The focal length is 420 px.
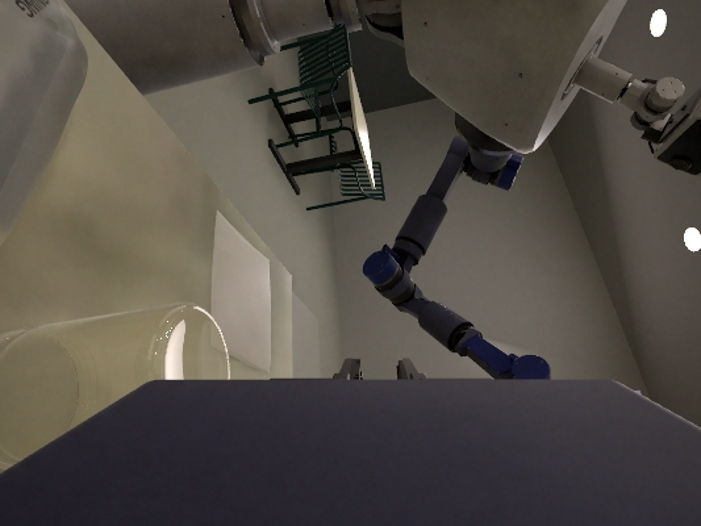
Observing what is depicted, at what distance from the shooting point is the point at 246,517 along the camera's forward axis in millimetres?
62

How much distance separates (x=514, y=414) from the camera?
0.317 feet

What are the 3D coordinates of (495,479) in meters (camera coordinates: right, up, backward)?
(0.025, -0.037, -0.070)

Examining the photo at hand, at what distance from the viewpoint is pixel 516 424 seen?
3.61 inches

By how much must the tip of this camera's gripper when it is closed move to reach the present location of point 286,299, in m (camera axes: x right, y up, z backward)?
(-0.148, -0.023, -0.691)

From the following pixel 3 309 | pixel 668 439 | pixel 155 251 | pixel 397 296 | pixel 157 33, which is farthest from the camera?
pixel 397 296

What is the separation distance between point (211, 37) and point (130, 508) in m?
0.733

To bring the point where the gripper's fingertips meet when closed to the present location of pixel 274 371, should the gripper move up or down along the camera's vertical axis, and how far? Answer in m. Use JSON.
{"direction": "down", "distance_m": 0.142}

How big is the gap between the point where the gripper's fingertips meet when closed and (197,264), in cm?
42.8

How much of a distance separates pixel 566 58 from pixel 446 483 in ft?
1.744

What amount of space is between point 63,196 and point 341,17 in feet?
1.686

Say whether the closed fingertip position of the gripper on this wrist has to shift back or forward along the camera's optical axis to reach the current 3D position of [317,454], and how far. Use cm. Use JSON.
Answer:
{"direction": "back", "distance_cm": 12.2}

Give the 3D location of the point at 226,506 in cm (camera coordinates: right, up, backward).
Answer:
(-1.9, -3.7, -6.5)

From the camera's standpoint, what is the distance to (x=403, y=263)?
85.8cm

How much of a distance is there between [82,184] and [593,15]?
53.6cm

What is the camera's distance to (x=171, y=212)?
0.529 meters

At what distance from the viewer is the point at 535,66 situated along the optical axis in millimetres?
495

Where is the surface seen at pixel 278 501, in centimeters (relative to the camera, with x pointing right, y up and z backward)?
(-1.1, -3.7, -6.6)

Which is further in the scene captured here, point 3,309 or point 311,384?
point 3,309

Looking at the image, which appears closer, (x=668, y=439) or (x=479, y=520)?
(x=479, y=520)

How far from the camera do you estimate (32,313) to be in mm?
324

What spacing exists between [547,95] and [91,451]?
0.591 meters

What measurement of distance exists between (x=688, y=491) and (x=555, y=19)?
508 millimetres

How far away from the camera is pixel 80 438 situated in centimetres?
8.9

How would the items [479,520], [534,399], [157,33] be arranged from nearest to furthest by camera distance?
[479,520], [534,399], [157,33]

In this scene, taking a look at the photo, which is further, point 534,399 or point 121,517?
point 534,399

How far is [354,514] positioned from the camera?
0.062m
